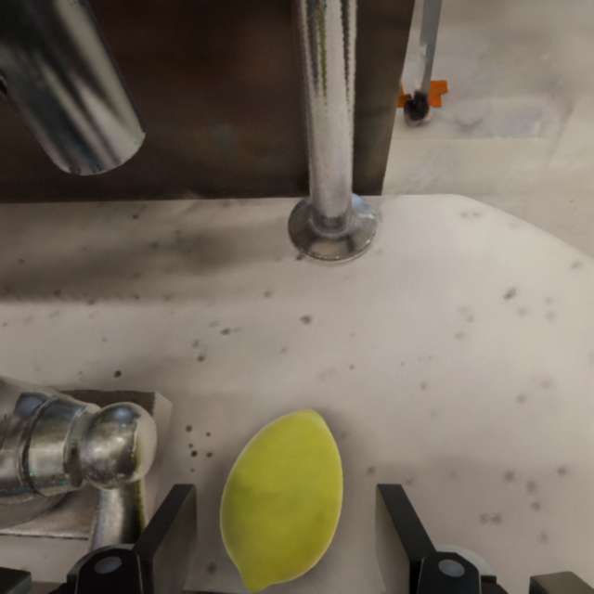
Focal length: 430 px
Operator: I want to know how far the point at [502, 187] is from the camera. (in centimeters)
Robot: About 92.4 centimeters.
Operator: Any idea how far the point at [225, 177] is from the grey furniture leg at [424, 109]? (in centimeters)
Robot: About 90.0 centimeters.
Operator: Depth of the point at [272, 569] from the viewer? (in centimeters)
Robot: About 12.5 centimeters.
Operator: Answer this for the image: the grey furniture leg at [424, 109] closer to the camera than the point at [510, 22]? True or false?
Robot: True.
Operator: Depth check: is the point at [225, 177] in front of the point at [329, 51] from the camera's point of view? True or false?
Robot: False.
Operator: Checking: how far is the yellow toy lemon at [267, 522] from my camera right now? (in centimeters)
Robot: About 12.6 centimeters.
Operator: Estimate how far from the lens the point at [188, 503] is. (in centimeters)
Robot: About 12.0 centimeters.
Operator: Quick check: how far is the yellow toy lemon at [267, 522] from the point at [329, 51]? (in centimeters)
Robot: About 13.8 centimeters.
